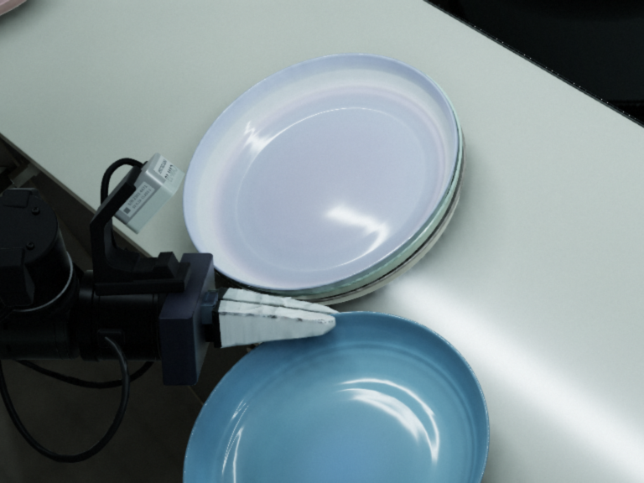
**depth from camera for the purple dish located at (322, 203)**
1.32 m

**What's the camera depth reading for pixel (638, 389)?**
1.19 m

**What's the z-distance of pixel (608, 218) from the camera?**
1.27 m

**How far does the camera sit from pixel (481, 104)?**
1.35 m

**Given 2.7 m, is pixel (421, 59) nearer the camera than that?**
Yes

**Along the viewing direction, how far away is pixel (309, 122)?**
1.37 m

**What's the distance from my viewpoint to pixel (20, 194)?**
1.19 m

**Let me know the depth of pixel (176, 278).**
1.22 m

